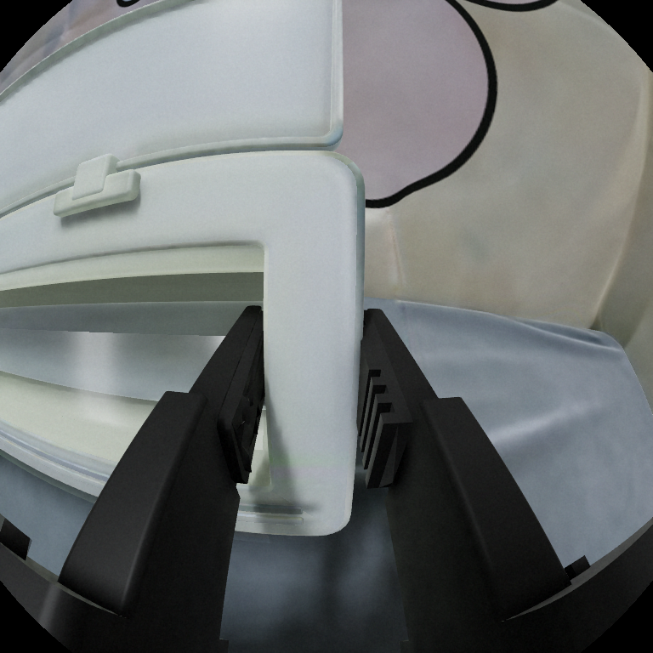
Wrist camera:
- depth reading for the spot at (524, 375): 18.7cm
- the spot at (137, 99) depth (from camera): 4.6cm
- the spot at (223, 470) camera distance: 3.4cm
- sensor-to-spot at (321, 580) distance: 10.0cm
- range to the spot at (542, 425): 15.6cm
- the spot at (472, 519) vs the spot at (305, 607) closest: the spot at (472, 519)
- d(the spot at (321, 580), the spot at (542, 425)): 17.6cm
